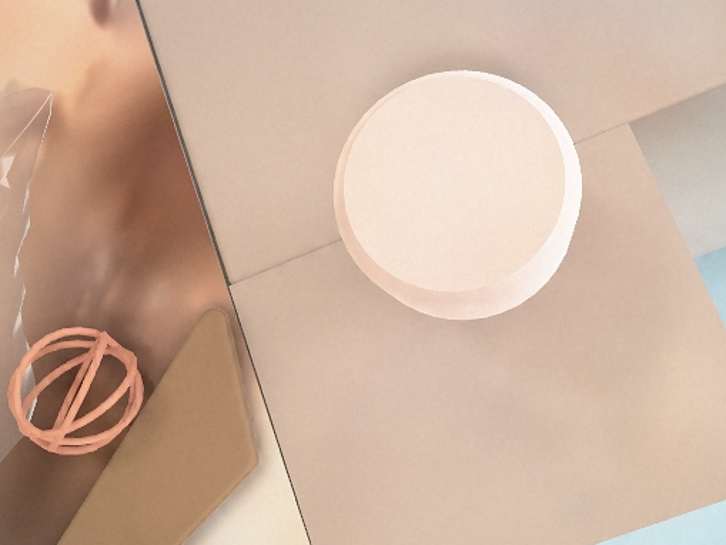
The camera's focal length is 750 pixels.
The 3D distance between the pink wireframe ball seen at 44,437 and the pale pink knob seen at 422,191 comes to 18.3 centimeters.
Looking at the pink wireframe ball seen at 44,437 and point 367,130, the camera sits closer to point 367,130.
Between the brown slab seen at 131,542 and the pale pink knob seen at 422,191, the one closer to the camera is the pale pink knob.
The estimated distance from the brown slab seen at 131,542 to point 367,130 is 20.5 centimeters.
Relative to the camera, point 462,82 sits at a depth of 22.5 centimeters.
A straight line from point 505,149 to point 77,535 would be 24.4 centimeters long.
The depth gap between point 505,149 and the farther point 19,408 is 8.0 centimeters.
